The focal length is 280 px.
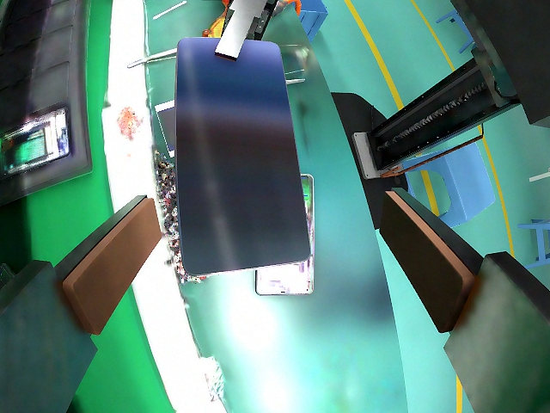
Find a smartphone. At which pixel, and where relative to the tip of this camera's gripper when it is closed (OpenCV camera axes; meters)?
(247, 214), offset (-0.014, 0.002, 0.075)

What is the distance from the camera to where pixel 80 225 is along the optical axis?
320 mm

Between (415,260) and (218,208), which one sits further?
(218,208)

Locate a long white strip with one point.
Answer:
[132,46]

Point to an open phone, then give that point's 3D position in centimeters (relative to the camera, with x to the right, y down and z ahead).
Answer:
(48, 144), at (-32.4, -8.8, 29.7)

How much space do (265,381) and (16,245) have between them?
414 mm

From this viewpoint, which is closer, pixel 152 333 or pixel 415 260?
pixel 415 260

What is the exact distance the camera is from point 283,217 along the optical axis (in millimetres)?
169

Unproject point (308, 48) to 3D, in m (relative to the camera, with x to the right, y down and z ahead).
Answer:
(0.062, -0.287, 0.446)

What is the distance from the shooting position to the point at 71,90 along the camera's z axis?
320 mm

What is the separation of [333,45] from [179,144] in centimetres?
164.3

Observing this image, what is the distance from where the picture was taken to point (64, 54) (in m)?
0.327

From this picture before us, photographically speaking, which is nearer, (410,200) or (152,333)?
(410,200)

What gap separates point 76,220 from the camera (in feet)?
1.046

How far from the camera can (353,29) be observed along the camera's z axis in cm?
153.2

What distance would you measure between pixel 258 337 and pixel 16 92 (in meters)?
0.552

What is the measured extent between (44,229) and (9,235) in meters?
0.074

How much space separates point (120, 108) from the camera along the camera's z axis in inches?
13.29

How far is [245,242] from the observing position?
159mm

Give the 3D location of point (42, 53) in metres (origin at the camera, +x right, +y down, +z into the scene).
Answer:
(-0.412, -0.270, 0.314)
